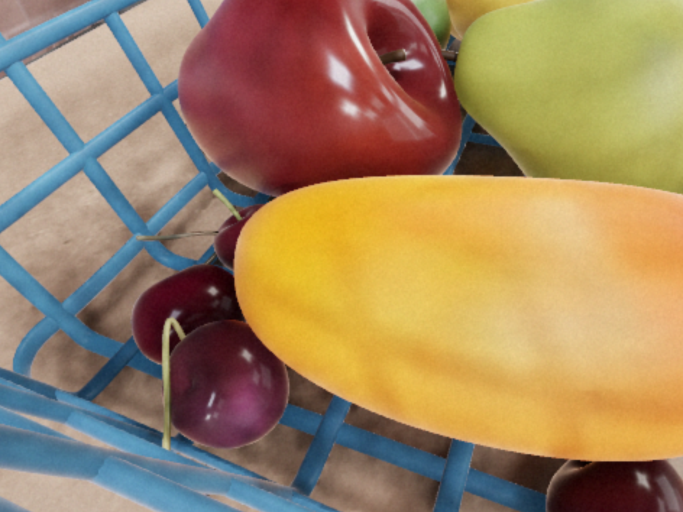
Can you estimate how far the green pear seen at (644, 65) is from the dark red fruit seen at (278, 78)?
8.1 cm
Estimate depth: the dark red fruit seen at (278, 78).
11.0 cm
camera to the green pear seen at (644, 65) distance pls
9.6 cm
I'd like the distance from the camera to the surface at (530, 418).
7.2 cm
How far does the surface at (362, 103) lie from the point of view of this shot?
10.7 cm
Which of the surface at (326, 288) and the surface at (418, 486) is the camera farther from?
the surface at (418, 486)
In terms of distance from the camera, does the surface at (78, 217) exceed the surface at (213, 41)?
yes
Find the distance between the surface at (350, 375) and the camera.
8.4 cm
